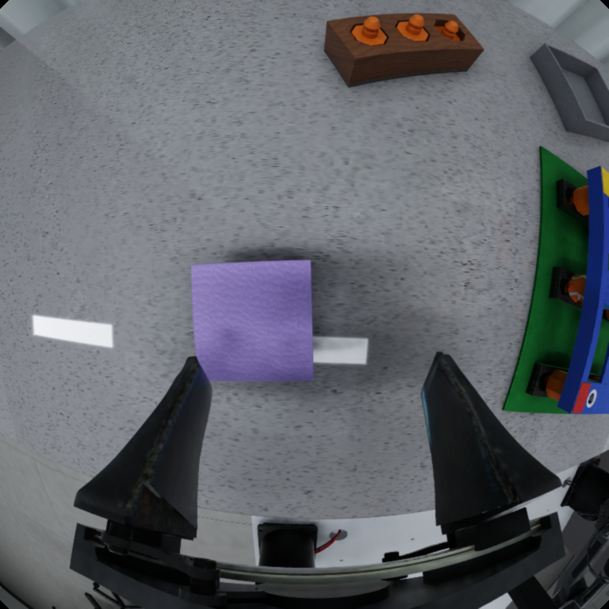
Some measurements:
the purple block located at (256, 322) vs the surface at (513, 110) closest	The purple block located at (256, 322)
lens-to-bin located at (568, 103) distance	0.165 meters
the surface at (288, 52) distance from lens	0.183 meters
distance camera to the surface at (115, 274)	0.194 meters
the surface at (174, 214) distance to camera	0.192 meters
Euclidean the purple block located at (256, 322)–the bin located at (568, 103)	0.377 meters
